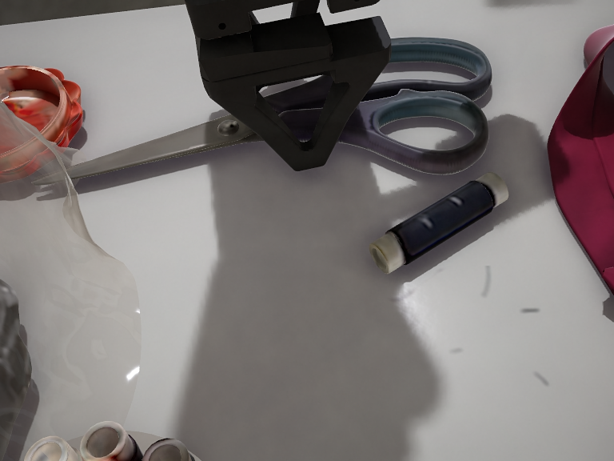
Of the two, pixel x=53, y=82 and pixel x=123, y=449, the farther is pixel x=53, y=82.
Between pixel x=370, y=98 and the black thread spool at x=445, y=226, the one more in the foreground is the black thread spool at x=445, y=226.
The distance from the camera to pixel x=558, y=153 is 286 millimetres.
